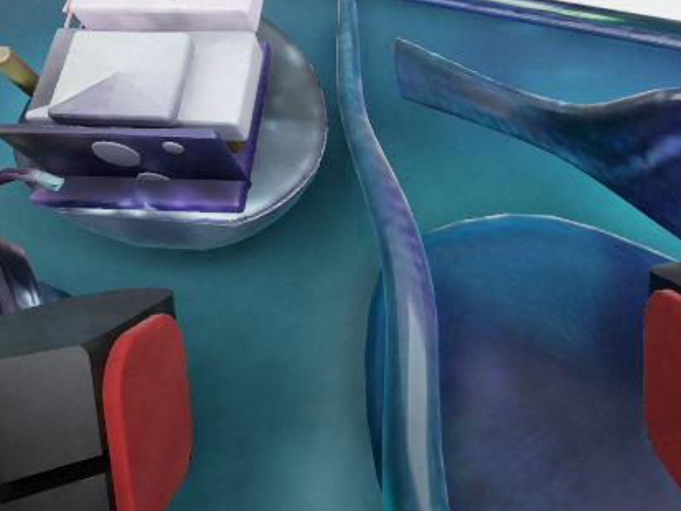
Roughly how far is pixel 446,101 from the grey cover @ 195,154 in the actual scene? around 3.0 inches
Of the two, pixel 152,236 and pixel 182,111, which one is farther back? pixel 152,236
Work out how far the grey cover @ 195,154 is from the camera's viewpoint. around 5.5 inches
